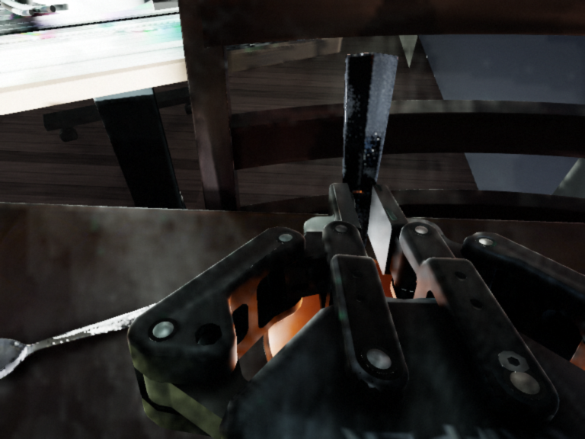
The distance from the camera to the spoon at (8, 363) is 23.3 cm.
The real-world distance between the spot at (37, 99) and the spot at (263, 221) is approximately 30.4 cm.
The spot at (445, 326) appears at a camera distance of 9.1 cm.
In the depth comparison of the spot at (83, 88) and the spot at (341, 142), the closer one is the spot at (341, 142).
The segment joining the spot at (27, 408) and the spoon at (8, 363) has a length of 3.2 cm.
The camera is separated from the spot at (27, 408) by 21.9 cm.
Of the spot at (263, 221) and the spot at (37, 99), the lower depth value goes to the spot at (263, 221).
